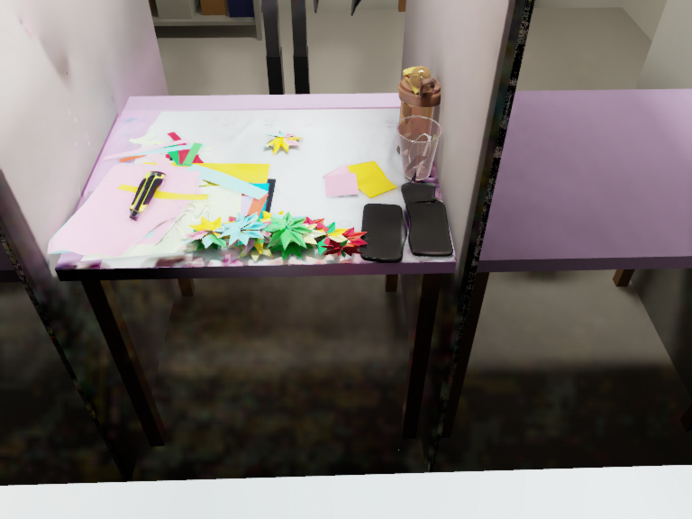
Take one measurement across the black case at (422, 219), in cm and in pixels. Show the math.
Real size ≈ 8.3 cm
Edge pixels: (409, 221), (446, 216)
Apparent size = √((446 - 409)² + (221 - 216)²) = 37 px
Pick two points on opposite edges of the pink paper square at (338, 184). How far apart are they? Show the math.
Real size ≈ 7.1 cm
Edge pixels: (325, 186), (356, 183)
Apparent size = √((356 - 325)² + (186 - 183)²) = 31 px
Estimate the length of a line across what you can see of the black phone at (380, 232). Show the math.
Real size ≈ 9.4 cm
Edge pixels: (361, 231), (407, 235)
Apparent size = √((407 - 361)² + (235 - 231)²) = 46 px
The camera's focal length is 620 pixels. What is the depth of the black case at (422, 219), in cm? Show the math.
Depth = focal length · real size / apparent size = 620 · 8.3 / 37 = 139.1 cm
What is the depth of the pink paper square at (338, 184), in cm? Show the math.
Depth = focal length · real size / apparent size = 620 · 7.1 / 31 = 142.0 cm
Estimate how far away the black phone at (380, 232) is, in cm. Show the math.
Depth = focal length · real size / apparent size = 620 · 9.4 / 46 = 126.7 cm
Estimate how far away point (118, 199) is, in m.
1.337
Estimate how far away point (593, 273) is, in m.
2.242
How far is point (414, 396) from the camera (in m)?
1.607
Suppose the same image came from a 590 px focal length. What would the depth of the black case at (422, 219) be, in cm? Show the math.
Depth = focal length · real size / apparent size = 590 · 8.3 / 37 = 132.4 cm
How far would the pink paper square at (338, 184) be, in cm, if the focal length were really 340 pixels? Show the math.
Depth = focal length · real size / apparent size = 340 · 7.1 / 31 = 77.9 cm
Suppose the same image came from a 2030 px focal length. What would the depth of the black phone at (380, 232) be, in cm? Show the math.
Depth = focal length · real size / apparent size = 2030 · 9.4 / 46 = 414.8 cm
